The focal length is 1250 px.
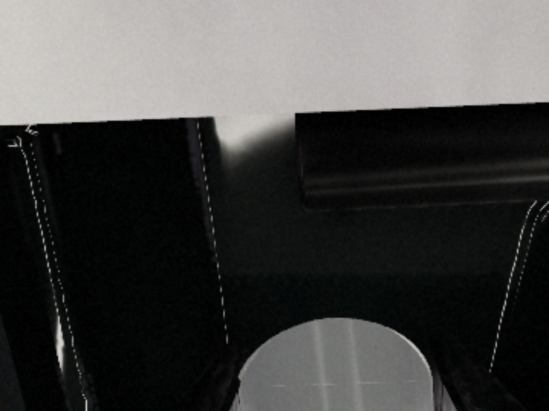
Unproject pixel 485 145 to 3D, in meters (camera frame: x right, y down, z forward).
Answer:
(0.024, -0.007, 0.143)

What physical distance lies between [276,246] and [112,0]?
0.288ft

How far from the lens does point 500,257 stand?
17.8 cm

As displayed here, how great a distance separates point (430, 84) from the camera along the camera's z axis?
3.90 inches

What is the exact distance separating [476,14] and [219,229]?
0.086 m

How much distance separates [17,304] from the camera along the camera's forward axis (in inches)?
5.08

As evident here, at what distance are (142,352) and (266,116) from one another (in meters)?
0.034

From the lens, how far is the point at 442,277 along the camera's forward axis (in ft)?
0.591

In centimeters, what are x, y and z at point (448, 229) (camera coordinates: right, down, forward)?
(2.4, 0.3, 17.4)

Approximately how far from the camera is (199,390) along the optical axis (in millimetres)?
123

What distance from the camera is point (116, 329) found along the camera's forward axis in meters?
0.147

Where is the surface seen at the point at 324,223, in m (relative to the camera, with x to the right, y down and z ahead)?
(0.007, 0.003, 0.174)

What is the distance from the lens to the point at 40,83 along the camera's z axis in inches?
3.89

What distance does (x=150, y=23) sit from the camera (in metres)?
0.094

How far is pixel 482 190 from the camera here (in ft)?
0.481
